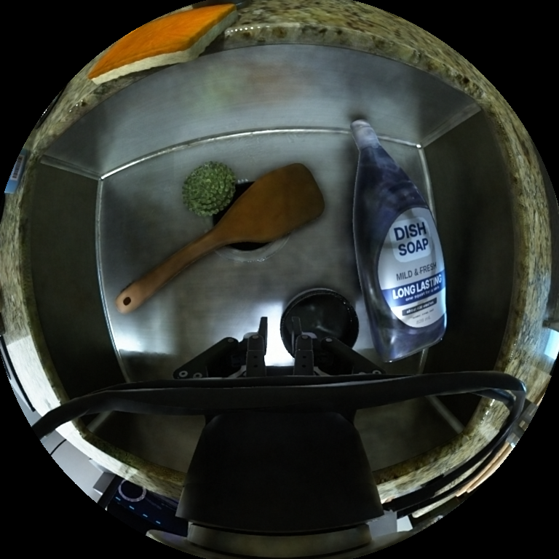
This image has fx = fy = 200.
If I'm looking through this camera, how far away is the green scrub brush located at column 218, row 184? Tell me briefly. -> Approximately 20.4 centimeters.
I'm checking: the wooden spatula located at column 281, row 201 further than 40 centimeters from the camera? Write 1 for yes and 0 for no. -> 0
Depth estimate for the dish soap bottle located at column 399, row 322, please. Tell me briefly. -> Its depth is about 18.3 centimeters.
Compared to the point at column 215, row 370, how much farther from the lens is the point at column 332, row 253? Tell me briefly. -> The point at column 332, row 253 sits 11.0 centimeters further back.
closest to cam between the point at column 326, row 279 and the point at column 370, row 308? Tell me briefly. -> It's the point at column 370, row 308.
Along the viewing direction, how far away is the point at column 333, row 124? Tell me briefly. -> It's 19.1 centimeters away.
Not the pixel distance, the real one: how far is the wooden spatula located at column 281, row 201 from the green scrub brush located at column 218, row 184? Tell me briefly. -> 7.6 centimeters
please estimate depth for the point at column 367, row 370
Tell me briefly. -> It's 10.5 centimeters away.
